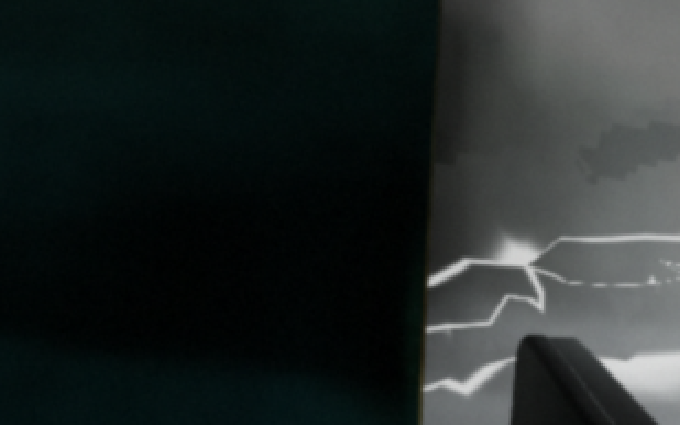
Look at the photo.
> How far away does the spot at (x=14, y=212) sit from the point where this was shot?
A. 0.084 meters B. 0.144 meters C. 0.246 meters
B.
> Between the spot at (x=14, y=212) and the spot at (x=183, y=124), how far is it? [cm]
2.1 centimeters
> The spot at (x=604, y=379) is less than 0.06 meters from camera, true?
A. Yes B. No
B.
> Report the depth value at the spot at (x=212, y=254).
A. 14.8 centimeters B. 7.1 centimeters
A.
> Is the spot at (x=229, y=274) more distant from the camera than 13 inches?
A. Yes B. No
B.
